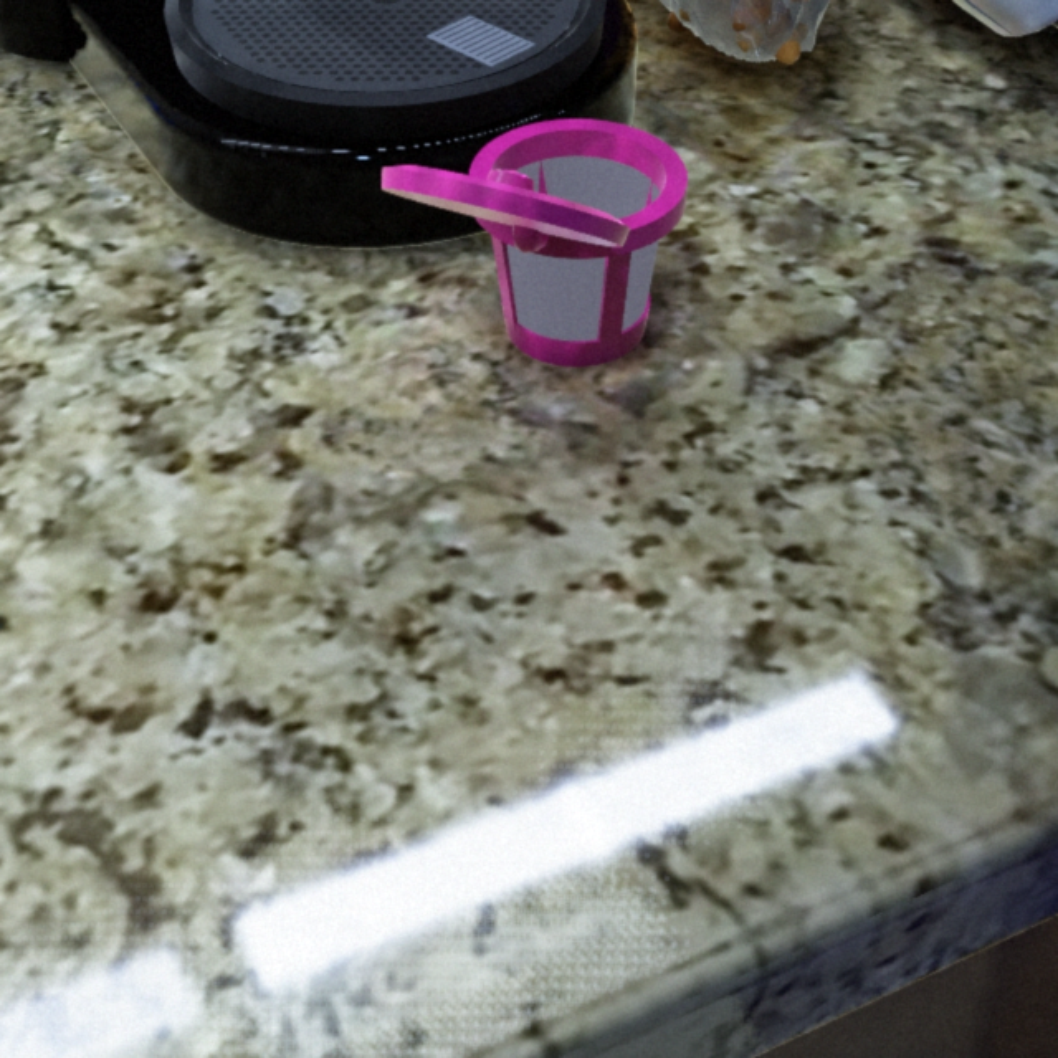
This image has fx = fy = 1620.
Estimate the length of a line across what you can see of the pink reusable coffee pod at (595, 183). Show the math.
Physical span: about 5.0 cm
Opposite edges: (497, 267), (653, 135)
Span in the image = sqrt((653 - 497)^2 + (267 - 135)^2) = 204 px
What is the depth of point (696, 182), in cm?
45.6
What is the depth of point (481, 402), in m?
0.387
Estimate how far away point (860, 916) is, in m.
0.286
